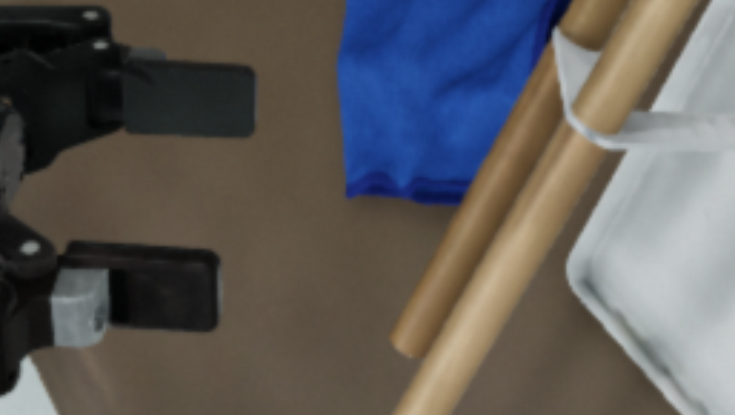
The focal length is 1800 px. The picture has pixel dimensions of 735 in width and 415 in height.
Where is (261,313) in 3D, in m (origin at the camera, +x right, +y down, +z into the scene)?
(-0.049, 0.049, 0.839)

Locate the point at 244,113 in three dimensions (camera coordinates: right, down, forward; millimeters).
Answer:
(-36, -27, 523)

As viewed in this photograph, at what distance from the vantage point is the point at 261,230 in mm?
837

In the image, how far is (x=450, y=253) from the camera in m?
0.563

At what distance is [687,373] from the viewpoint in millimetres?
634

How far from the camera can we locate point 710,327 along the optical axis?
625mm

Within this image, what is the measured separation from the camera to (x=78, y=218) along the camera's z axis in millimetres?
965

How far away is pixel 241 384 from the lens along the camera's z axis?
0.853 meters

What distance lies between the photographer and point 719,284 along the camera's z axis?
621 millimetres

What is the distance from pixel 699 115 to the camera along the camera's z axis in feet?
1.708

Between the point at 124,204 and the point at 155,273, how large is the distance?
1.621ft

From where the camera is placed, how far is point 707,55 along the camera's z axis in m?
0.621

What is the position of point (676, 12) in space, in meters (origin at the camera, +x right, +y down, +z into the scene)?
(0.080, -0.050, 0.463)

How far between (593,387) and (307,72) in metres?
0.215
